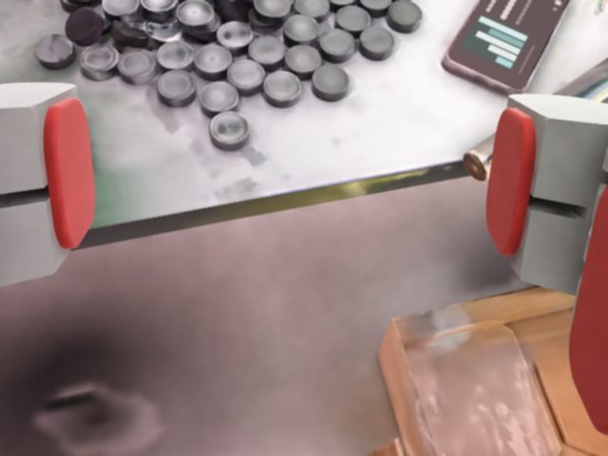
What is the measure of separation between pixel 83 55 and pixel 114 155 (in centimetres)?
10.3

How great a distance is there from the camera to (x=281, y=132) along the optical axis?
481mm

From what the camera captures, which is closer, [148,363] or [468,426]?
[468,426]

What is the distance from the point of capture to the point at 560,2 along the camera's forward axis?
553 millimetres

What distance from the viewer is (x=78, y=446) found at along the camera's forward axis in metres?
0.997

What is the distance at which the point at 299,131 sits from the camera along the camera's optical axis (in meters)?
0.483

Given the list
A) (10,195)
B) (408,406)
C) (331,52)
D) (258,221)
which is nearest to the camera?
(10,195)

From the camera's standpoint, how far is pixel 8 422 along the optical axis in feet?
3.304

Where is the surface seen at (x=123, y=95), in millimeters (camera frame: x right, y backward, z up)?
(-158, -489, 116)

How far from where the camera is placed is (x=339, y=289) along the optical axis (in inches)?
45.45

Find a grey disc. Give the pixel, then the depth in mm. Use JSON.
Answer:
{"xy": [137, 68], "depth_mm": 489}

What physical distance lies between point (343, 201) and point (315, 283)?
20.4 centimetres

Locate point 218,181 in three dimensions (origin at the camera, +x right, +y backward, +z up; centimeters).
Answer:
(-6.9, -45.6, 3.8)

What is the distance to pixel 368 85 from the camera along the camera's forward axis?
50.9cm

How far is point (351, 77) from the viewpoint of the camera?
51.2 centimetres

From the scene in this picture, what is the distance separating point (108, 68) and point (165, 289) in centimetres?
70.7

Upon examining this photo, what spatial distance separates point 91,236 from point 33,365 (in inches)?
29.27

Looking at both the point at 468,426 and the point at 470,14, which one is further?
the point at 468,426
